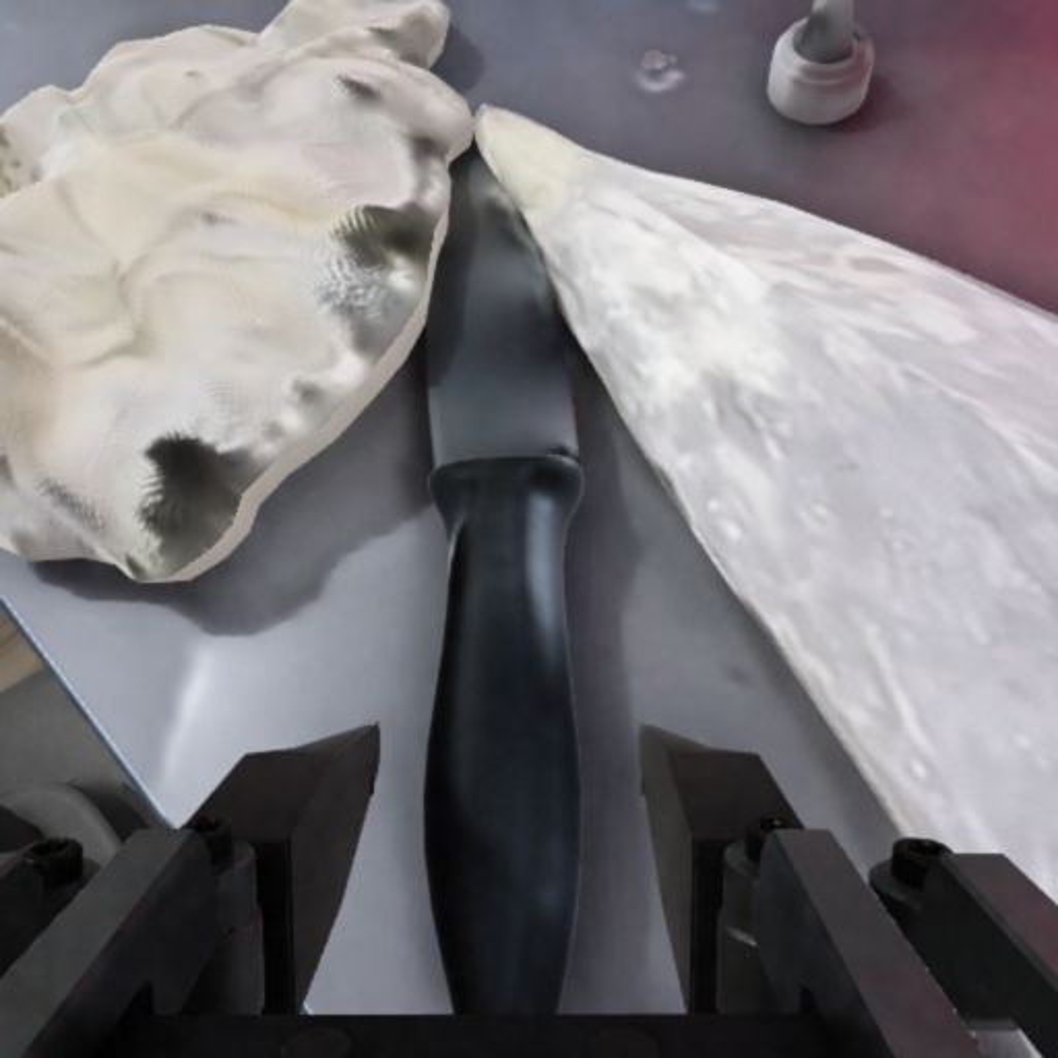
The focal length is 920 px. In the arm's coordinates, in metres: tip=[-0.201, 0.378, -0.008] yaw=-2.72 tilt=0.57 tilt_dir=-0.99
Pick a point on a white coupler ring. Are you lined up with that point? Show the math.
White coupler ring: at (796, 77)
Where the gripper would land: (520, 766)
Offset right in the picture ≈ 0.071 m
Offset up in the picture ≈ 0.170 m
Picture right, in the arm's axes = (cos(yaw), sin(yaw)) = (cos(-2.72), sin(-2.72)) = (-0.912, -0.409)
Picture up, in the arm's axes = (-sin(yaw), cos(yaw)) = (0.409, -0.912)
Move = offset right × picture right + offset up × picture up = 0.071 × (-0.912, -0.409) + 0.170 × (0.409, -0.912) = (0.005, -0.184) m
Target = tip + move = (-0.201, 0.378) + (0.005, -0.184) = (-0.196, 0.194) m
Length of the move = √(0.005² + (-0.184)²) = 0.184 m
Lined up (within 0.02 m)? 0.184 ≥ 0.02, so no
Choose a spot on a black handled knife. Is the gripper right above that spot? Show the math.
Black handled knife: at (532, 494)
Where the gripper would land: (520, 766)
Offset right in the picture ≈ 0.005 m
Offset up in the picture ≈ 0.047 m
Picture right, in the arm's axes = (cos(yaw), sin(yaw)) = (cos(-2.72), sin(-2.72)) = (-0.912, -0.409)
Picture up, in the arm's axes = (-sin(yaw), cos(yaw)) = (0.409, -0.912)
Move = offset right × picture right + offset up × picture up = 0.005 × (-0.912, -0.409) + 0.047 × (0.409, -0.912) = (0.015, -0.045) m
Target = tip + move = (-0.201, 0.378) + (0.015, -0.045) = (-0.186, 0.333) m
Length of the move = √(0.015² + (-0.045)²) = 0.047 m
Lined up (within 0.02 m)? 0.047 ≥ 0.02, so no
